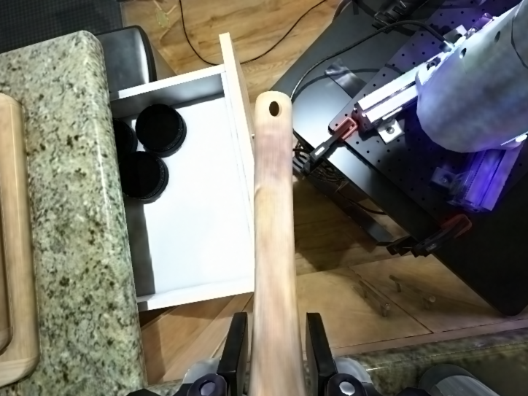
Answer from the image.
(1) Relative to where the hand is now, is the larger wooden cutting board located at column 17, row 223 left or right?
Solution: left
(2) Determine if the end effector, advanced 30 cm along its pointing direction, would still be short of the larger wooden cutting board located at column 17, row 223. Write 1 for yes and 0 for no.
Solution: 0
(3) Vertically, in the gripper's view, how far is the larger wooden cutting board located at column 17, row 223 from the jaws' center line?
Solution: up by 1.0 cm
